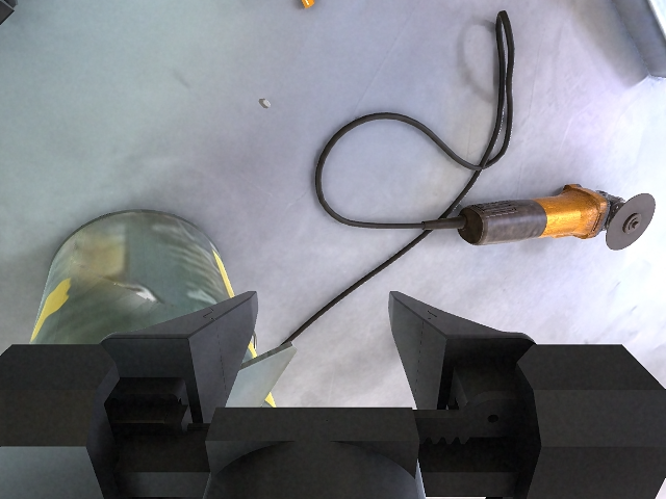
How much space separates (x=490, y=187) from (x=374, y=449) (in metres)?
0.527

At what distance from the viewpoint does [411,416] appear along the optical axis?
0.102 m

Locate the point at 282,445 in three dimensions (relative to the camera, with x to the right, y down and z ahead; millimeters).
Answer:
(-11, 44, 95)

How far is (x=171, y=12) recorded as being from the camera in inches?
13.41

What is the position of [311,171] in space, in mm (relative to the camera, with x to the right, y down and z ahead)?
(-23, -83, 454)

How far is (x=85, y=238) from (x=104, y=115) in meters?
0.104

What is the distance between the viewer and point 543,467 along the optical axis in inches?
4.14

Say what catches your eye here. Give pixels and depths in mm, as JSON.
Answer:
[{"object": "black cord", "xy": [336, 136], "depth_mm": 439}]

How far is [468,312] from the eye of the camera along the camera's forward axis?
0.676 m

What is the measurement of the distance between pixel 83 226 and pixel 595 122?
63.9 centimetres

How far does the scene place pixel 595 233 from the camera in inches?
23.61

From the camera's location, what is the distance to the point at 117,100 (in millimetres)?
354

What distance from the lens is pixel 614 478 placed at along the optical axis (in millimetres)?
107

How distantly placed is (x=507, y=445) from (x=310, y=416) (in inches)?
2.41

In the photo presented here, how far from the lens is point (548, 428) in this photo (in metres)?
0.103

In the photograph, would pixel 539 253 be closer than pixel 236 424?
No

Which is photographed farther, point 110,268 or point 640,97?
point 640,97

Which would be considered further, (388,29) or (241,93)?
(388,29)
